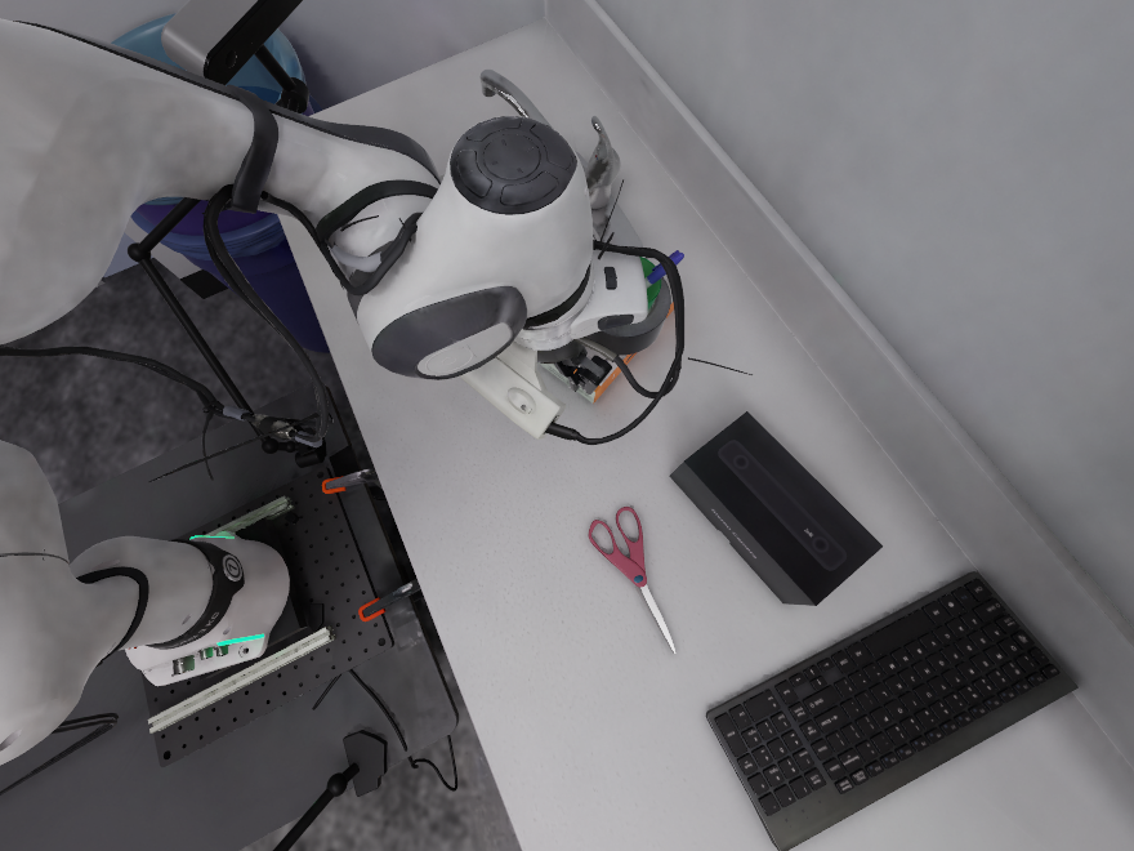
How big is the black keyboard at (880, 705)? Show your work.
Physical size ≈ 36.8 cm
Endpoints: (742, 783), (1025, 625)
Apparent size = √((1025 - 742)² + (783 - 625)²) = 324 px
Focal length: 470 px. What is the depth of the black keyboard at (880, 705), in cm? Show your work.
Depth = focal length × physical size / apparent size = 470 × 36.8 / 324 = 53.4 cm
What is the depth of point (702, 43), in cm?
61.8
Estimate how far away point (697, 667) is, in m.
0.557
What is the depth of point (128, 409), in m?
1.718
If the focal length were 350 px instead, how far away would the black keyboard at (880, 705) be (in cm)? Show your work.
Depth = focal length × physical size / apparent size = 350 × 36.8 / 324 = 39.8 cm
